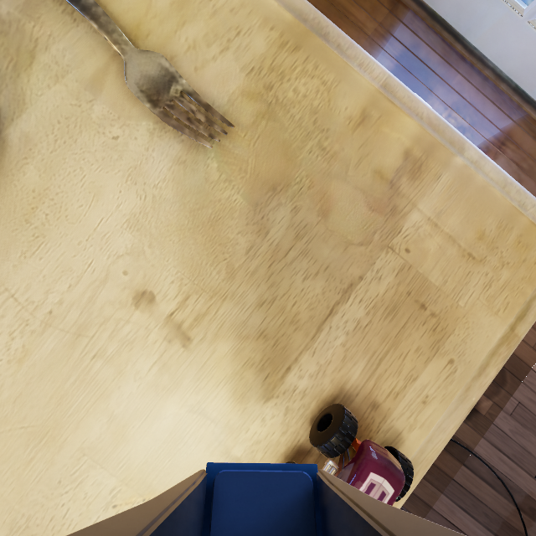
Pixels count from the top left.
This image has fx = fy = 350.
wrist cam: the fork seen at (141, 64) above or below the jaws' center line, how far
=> 13 centimetres up
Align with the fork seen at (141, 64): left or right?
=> Left
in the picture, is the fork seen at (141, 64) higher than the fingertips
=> Yes
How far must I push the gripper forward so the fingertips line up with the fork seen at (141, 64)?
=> 15 centimetres
